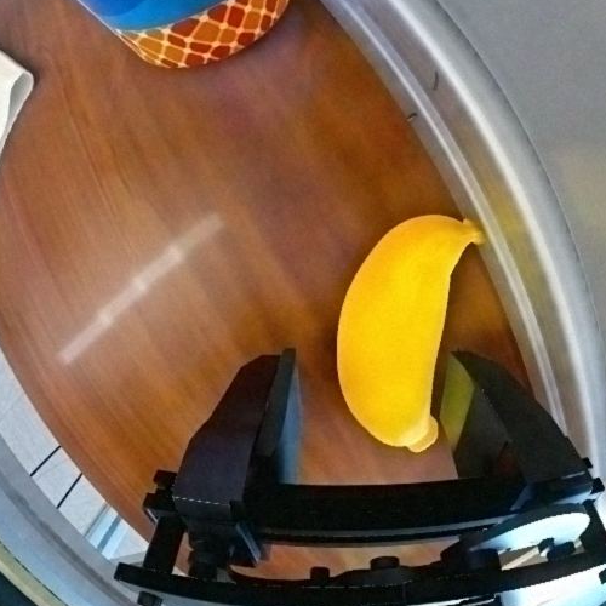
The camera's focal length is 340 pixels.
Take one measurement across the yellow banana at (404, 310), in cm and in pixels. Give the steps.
Real span ≈ 6.4 cm
Opposite edges: (374, 436), (427, 215)
Apparent span = √((427 − 374)² + (436 − 215)²) = 227 px
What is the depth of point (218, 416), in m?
0.067
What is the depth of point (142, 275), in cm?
10.3
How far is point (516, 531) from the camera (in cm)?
4.1
